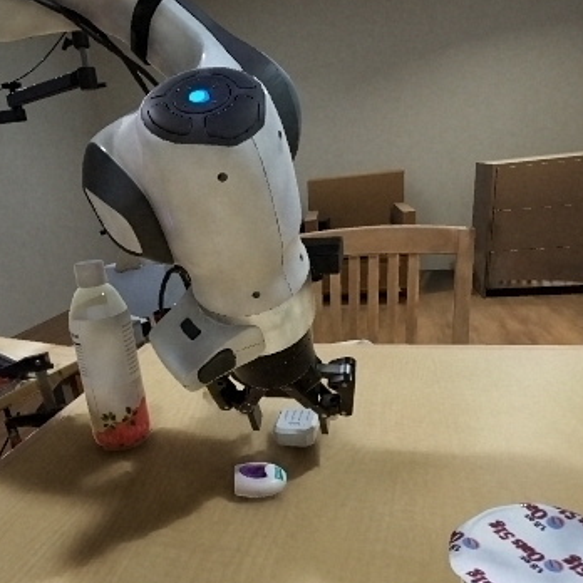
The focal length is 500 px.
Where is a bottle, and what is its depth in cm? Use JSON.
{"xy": [103, 342], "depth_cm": 51.1}
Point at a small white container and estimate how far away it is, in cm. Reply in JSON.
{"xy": [257, 474], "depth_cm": 45.1}
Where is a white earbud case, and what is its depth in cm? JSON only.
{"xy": [287, 428], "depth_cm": 52.2}
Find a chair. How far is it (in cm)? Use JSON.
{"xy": [436, 237], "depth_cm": 112.0}
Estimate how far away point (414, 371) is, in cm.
66.8
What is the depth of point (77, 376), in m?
2.04
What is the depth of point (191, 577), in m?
0.37
